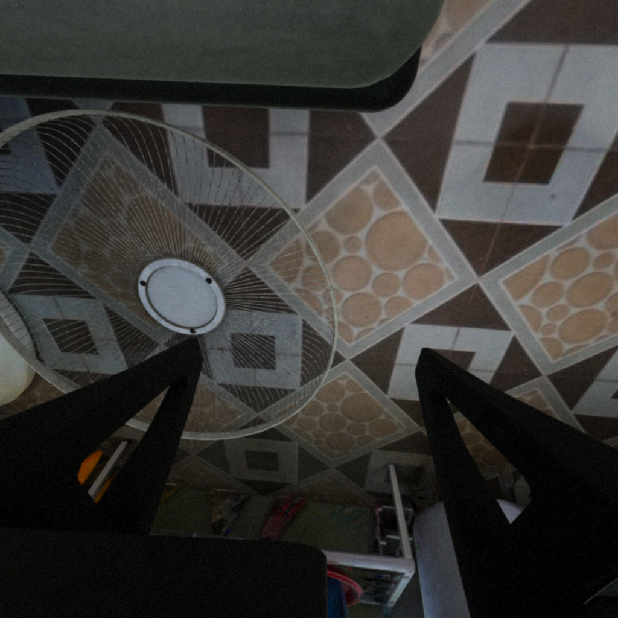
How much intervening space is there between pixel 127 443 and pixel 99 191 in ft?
1.683

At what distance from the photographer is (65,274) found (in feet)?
1.305

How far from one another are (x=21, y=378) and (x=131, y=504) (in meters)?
0.604

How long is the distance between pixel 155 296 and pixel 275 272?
0.604 feet

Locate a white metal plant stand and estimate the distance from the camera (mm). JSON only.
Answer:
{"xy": [404, 567], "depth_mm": 451}

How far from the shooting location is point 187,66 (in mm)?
141

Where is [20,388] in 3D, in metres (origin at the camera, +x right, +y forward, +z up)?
(-0.507, 0.513, -0.140)

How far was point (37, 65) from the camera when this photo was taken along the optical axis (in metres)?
0.148

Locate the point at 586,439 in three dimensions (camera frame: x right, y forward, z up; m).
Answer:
(0.057, 0.060, -0.027)

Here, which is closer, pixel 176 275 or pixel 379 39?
pixel 379 39

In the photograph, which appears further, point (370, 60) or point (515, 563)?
point (370, 60)

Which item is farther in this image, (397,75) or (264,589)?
(397,75)

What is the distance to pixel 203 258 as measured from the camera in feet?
1.243

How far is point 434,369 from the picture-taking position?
0.103 meters

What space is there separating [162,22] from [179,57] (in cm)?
1.4

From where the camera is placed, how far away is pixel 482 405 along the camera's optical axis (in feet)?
0.249

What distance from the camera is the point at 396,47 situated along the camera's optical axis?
5.00 inches

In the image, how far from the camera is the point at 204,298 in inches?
16.25
